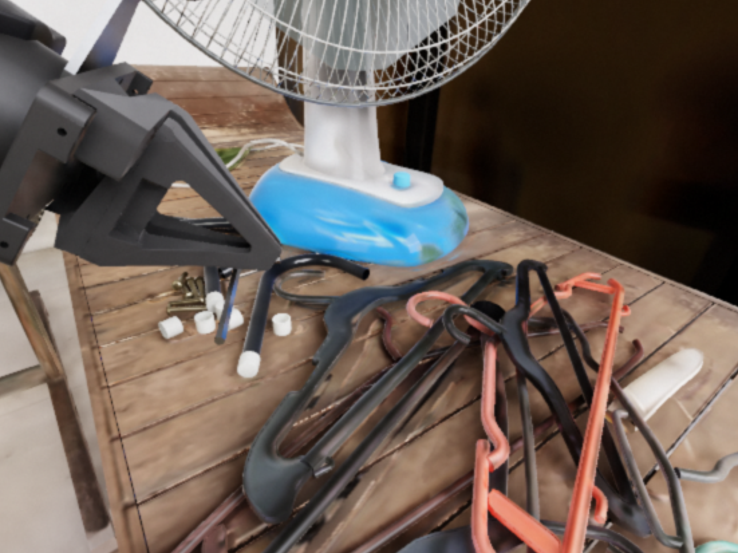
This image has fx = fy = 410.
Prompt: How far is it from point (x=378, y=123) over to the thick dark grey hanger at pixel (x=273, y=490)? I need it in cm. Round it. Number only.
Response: 99

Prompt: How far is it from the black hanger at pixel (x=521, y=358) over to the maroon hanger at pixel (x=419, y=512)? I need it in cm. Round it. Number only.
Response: 13

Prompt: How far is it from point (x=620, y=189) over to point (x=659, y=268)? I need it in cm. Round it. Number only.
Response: 14

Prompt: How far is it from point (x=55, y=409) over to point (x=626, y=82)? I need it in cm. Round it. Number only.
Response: 97

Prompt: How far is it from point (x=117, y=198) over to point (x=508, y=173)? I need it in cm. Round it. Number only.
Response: 76

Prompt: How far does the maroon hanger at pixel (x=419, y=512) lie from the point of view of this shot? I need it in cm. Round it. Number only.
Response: 21

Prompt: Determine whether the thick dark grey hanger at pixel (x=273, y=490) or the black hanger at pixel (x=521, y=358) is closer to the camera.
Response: thick dark grey hanger

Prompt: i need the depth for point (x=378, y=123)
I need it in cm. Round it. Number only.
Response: 105

